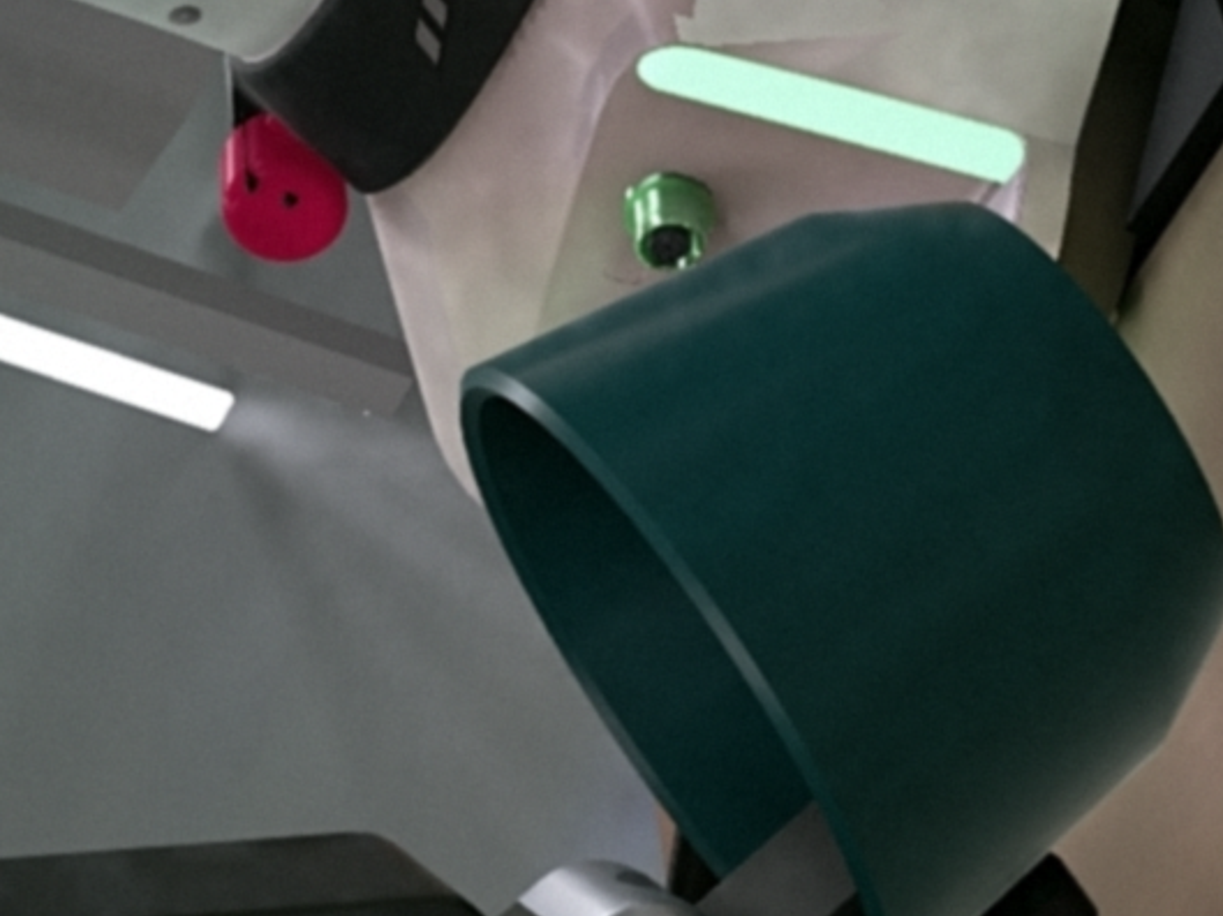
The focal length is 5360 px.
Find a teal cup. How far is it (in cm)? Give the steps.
Pixel: (849, 516)
Opposite edges: (724, 252), (1032, 867)
Apparent size = sqrt((1032 - 724)^2 + (867 - 252)^2) = 688 px
Real size: about 5.8 cm
Depth = focal length * real size / apparent size = 5360 * 5.8 / 688 = 45.2 cm
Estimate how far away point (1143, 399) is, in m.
0.448
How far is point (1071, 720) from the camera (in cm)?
44.4
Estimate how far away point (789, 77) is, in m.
1.006
